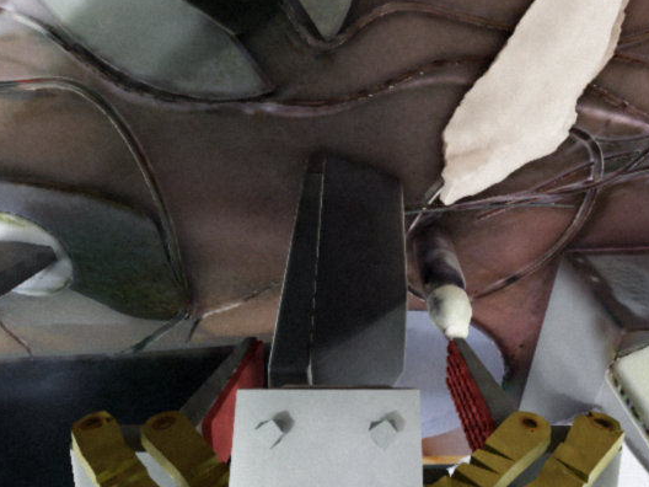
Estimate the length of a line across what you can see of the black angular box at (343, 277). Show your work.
Real span ≈ 5.9 cm
Endpoints: (286, 267), (407, 289)
Span in the image = √((407 - 286)² + (289 - 267)²) = 123 px
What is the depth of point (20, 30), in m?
0.256
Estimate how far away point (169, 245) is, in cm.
33.9
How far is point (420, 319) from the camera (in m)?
0.394
